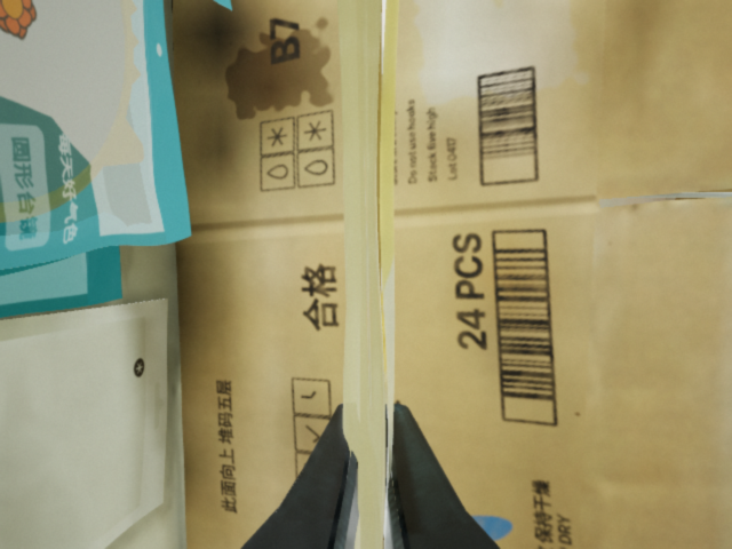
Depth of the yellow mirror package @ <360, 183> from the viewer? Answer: roughly 7.6cm
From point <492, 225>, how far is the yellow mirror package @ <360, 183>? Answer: roughly 18.9cm
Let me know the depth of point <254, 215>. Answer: roughly 29.8cm
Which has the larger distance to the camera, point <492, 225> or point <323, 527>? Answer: point <492, 225>
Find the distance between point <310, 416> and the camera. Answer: roughly 29.7cm
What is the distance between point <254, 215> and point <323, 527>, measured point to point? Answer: roughly 25.1cm
